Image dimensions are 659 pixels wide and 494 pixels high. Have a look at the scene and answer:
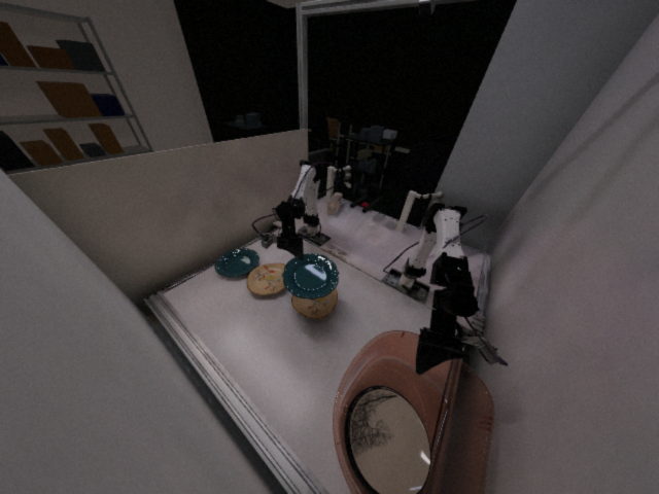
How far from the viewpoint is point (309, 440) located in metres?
0.545

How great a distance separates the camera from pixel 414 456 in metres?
0.511

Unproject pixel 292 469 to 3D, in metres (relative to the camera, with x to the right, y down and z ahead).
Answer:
(-0.096, 0.584, 0.515)

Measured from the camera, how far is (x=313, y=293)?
0.685 m

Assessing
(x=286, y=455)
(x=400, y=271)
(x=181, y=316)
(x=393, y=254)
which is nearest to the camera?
(x=286, y=455)

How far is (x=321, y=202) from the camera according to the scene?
63.65 inches

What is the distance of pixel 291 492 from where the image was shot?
48.6 centimetres

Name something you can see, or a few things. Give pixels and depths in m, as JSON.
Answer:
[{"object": "scalloped teal plate", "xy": [313, 282], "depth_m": 0.729}, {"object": "grey white plate", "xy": [386, 469], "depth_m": 0.492}, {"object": "cream bird plate", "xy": [265, 285], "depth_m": 0.927}]

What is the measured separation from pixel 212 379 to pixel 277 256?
23.45 inches

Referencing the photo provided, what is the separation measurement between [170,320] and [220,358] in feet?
0.996

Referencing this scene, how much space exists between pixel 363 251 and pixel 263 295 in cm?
61.1

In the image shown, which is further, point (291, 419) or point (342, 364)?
point (342, 364)

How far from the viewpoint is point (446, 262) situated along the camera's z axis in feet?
1.690

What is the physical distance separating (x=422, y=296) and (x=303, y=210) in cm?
69.0

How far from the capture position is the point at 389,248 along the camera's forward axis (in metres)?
1.209

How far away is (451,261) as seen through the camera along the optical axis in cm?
51.6

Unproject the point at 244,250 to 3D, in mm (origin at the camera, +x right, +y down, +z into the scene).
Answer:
(-472, 20, 1091)

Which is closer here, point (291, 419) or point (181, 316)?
point (291, 419)
